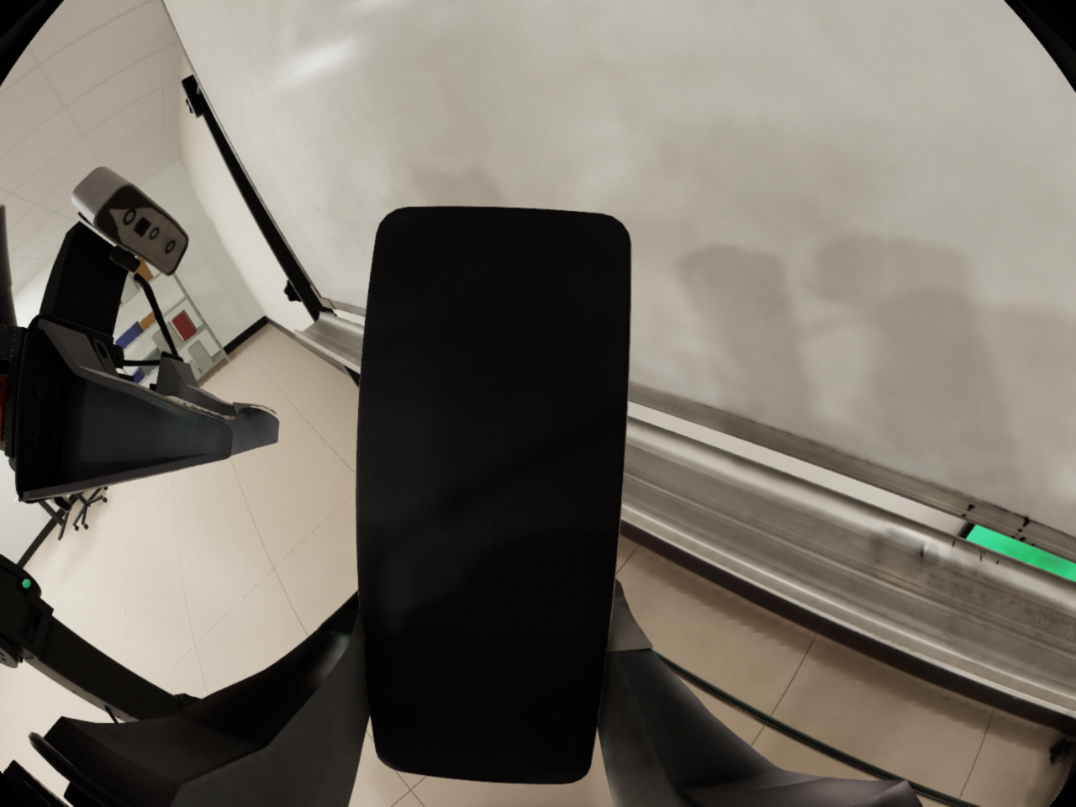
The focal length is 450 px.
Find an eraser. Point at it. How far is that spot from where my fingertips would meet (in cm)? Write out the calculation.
Where the fingertips would meet: pixel (490, 595), depth ≈ 9.9 cm
Eraser: pixel (479, 340), depth ≈ 7.8 cm
Forward = object depth - fingertip depth = 7.8 - 9.9 = -2.1 cm
Right of the fingertips ≈ 0.1 cm
Down from the fingertips ≈ -5.6 cm
Total distance = √(forward² + right² + down²) = √((-2.1)² + 0.1² + (-5.6)²) = 6.0 cm
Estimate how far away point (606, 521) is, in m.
0.078
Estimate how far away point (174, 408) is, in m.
0.109
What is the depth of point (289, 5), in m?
0.224
